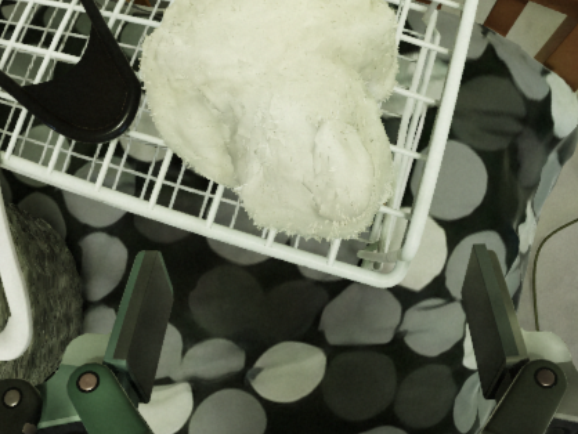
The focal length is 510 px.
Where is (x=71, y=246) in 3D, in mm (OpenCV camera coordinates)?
(-257, 37, 562)

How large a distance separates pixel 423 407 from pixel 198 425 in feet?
0.806

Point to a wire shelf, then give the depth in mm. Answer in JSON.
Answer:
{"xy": [231, 237], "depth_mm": 213}

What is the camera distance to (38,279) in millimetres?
410

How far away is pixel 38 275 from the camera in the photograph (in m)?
0.410

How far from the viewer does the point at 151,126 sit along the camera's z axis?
1.906 ft

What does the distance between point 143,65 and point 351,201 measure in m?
0.104

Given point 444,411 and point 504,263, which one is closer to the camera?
point 444,411

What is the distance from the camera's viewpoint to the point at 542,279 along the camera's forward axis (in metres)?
1.299

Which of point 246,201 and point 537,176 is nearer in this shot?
point 246,201

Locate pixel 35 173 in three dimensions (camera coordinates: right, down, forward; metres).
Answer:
(-0.120, -0.019, 0.219)

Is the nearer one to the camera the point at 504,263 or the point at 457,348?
the point at 457,348

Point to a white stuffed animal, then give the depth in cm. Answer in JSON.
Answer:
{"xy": [299, 43], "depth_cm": 14.6}

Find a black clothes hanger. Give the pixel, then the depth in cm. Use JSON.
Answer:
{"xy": [69, 107], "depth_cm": 21.3}

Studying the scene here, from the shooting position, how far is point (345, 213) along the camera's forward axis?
140 mm

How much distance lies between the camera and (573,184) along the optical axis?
4.433 feet

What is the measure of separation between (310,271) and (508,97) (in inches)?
12.52

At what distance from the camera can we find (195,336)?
21.37 inches

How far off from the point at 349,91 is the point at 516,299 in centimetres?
58.4

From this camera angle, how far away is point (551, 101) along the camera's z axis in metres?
0.607
